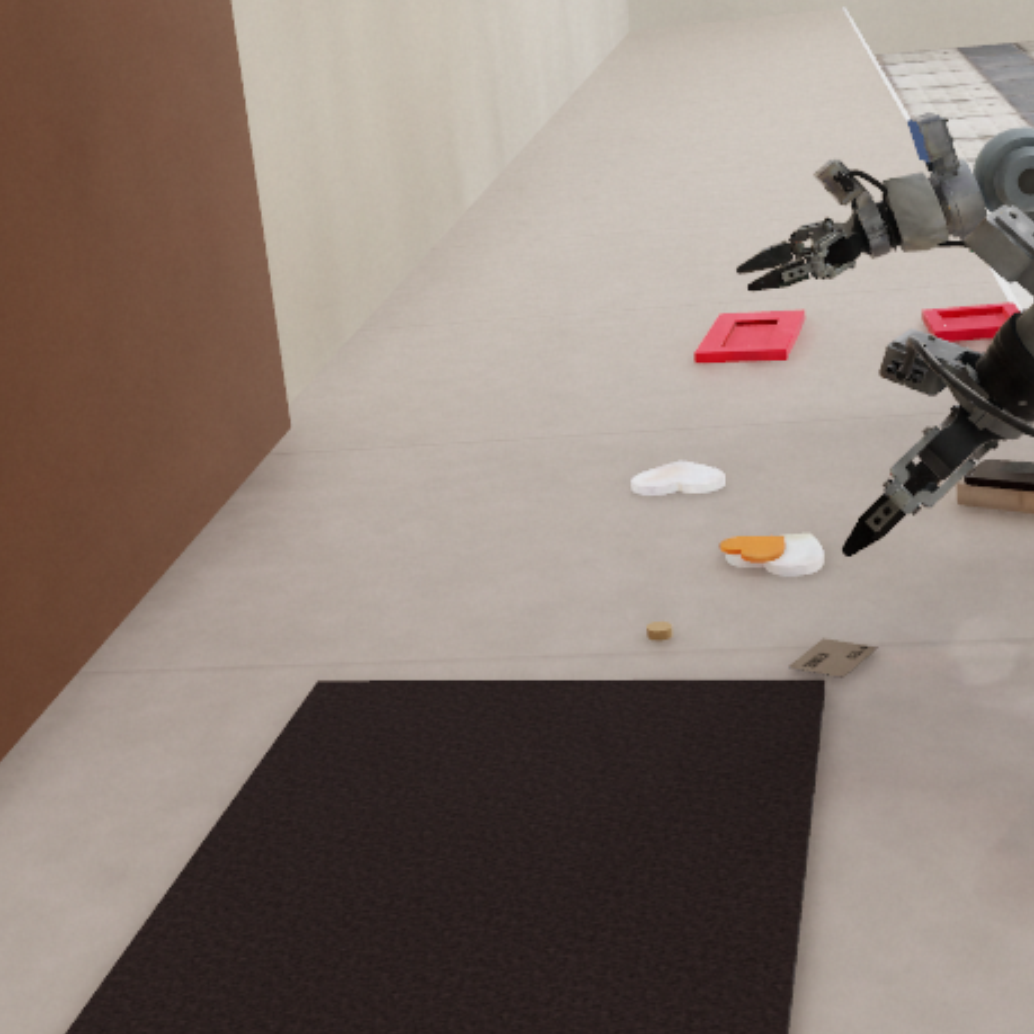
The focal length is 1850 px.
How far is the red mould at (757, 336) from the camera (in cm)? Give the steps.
Real size: about 11.7 cm
Opposite edges: (702, 339), (799, 334)
Apparent size = sqrt((799 - 702)^2 + (339 - 334)^2) = 97 px
Distance = focal length * real size / apparent size = 1850 * 11.7 / 97 = 223.1 cm
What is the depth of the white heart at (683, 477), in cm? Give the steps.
Real size: about 9.0 cm
Opposite edges: (630, 480), (724, 475)
Apparent size = sqrt((724 - 630)^2 + (480 - 475)^2) = 94 px
Distance = focal length * real size / apparent size = 1850 * 9.0 / 94 = 177.1 cm
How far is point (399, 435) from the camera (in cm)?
208.6
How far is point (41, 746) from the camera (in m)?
1.383
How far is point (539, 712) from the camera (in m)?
1.314
